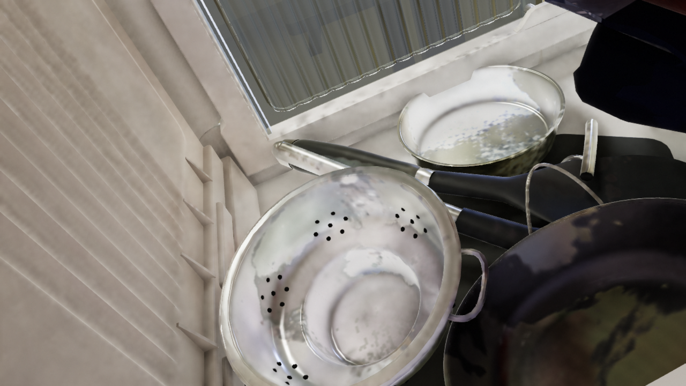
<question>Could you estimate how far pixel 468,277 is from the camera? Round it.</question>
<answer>23 centimetres</answer>
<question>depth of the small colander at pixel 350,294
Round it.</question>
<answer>23 centimetres</answer>
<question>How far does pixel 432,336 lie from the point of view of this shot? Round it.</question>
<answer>15 centimetres</answer>
